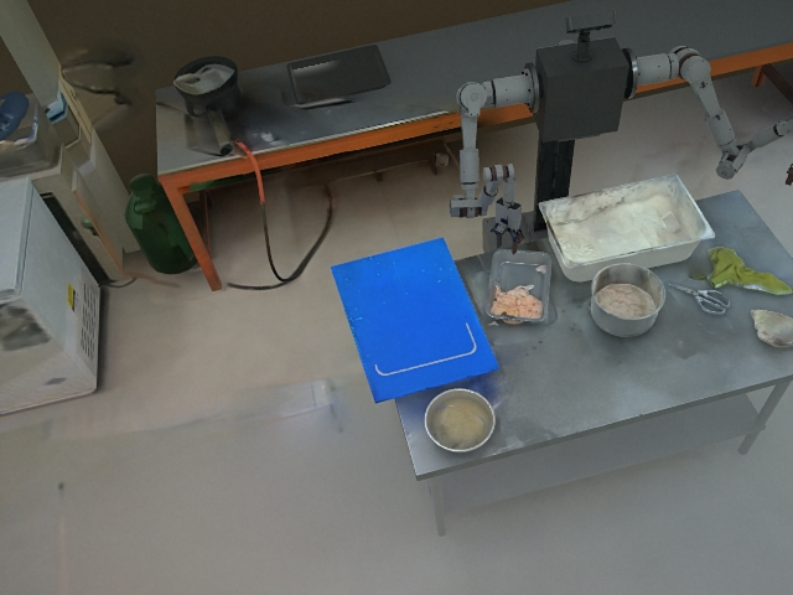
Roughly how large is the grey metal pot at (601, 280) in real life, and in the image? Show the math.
Actual span ≈ 25.8 cm
Edges: (628, 262), (628, 336)
Span in the image = 336 - 262 = 74 px
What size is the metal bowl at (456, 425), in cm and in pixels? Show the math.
Actual span ≈ 20.7 cm
Edges: (436, 443), (483, 396)
Span in the image = sqrt((483 - 436)^2 + (443 - 396)^2) = 66 px
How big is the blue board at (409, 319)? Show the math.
Actual span ≈ 41.8 cm
Edges: (353, 337), (469, 300)
Span in the image = sqrt((469 - 353)^2 + (337 - 300)^2) = 122 px
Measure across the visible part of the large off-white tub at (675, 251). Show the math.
Actual span ≈ 54.5 cm
Edges: (551, 244), (701, 212)
Span in the image = sqrt((701 - 551)^2 + (244 - 212)^2) = 153 px
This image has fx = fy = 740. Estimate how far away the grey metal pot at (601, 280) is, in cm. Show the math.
Distance = focal length * actual span / span in the image = 740 * 25.8 / 74 = 258.0 cm
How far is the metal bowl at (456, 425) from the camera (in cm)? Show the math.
Distance = focal length * actual span / span in the image = 740 * 20.7 / 66 = 232.1 cm
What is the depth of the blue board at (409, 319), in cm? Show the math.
Distance = focal length * actual span / span in the image = 740 * 41.8 / 122 = 253.5 cm
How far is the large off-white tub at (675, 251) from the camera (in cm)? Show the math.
Distance = focal length * actual span / span in the image = 740 * 54.5 / 153 = 263.6 cm
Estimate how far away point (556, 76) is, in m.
2.413
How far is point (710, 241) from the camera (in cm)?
272.0
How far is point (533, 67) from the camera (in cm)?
246.9
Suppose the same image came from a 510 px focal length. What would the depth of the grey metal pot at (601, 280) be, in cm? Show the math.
Distance = focal length * actual span / span in the image = 510 * 25.8 / 74 = 177.8 cm
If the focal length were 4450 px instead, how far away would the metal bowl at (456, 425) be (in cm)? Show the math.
Distance = focal length * actual span / span in the image = 4450 * 20.7 / 66 = 1395.7 cm
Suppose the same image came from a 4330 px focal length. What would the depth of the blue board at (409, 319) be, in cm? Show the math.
Distance = focal length * actual span / span in the image = 4330 * 41.8 / 122 = 1483.6 cm
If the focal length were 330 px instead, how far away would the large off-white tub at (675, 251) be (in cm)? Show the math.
Distance = focal length * actual span / span in the image = 330 * 54.5 / 153 = 117.5 cm
